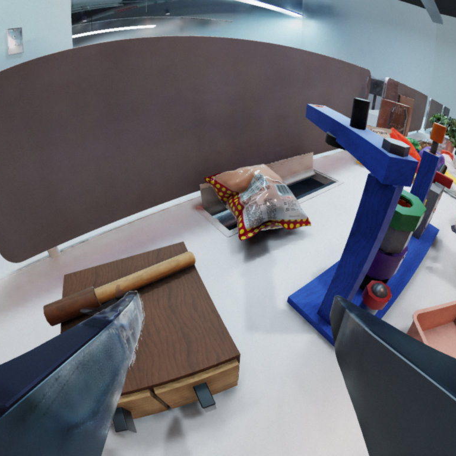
Q1. Needed: the hand-frame displacement taking the fingertips to pixel [163, 41]. (Unit: centimeters) Round it.
A1. 11 left, then 24 up, then 33 forward

Q2. hmm, pixel [242, 439]... left of my hand or right?
A2. right

Q3. What's the spacing between the jaw tips and the red-topped cylinder? (Unit: centimeters) Round it. Just the number.
A3. 23

Q4. In this wrist-cam shot, is pixel [153, 313] right of the fingers? Return a boolean.
A4. False

Q5. Per the end effector's camera, does it need to go up or down to point at pixel [153, 313]?
A5. down

Q6. Per the end effector's camera, does it need to go up or down to point at pixel [242, 439]?
A6. down

